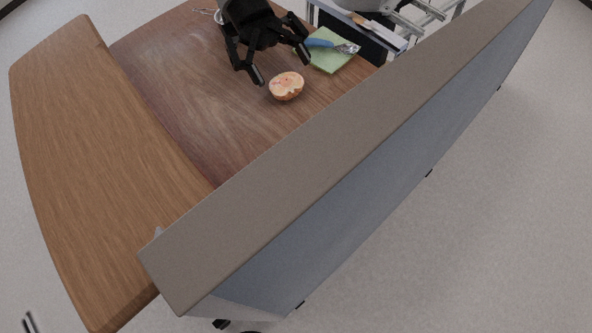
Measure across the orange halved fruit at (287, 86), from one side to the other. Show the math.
Actual size: about 4.9 cm
Opposite edges: (281, 73), (293, 97)
Size in pixels = sqrt((293 - 281)^2 + (97 - 73)^2) = 27 px
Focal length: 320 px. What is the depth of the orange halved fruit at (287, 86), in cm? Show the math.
Depth = focal length * actual size / size in pixels = 320 * 4.9 / 27 = 58.1 cm
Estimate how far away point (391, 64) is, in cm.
30.5
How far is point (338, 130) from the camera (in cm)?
25.5
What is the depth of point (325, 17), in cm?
77.3
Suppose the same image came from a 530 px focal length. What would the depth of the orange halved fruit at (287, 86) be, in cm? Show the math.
Depth = focal length * actual size / size in pixels = 530 * 4.9 / 27 = 96.2 cm
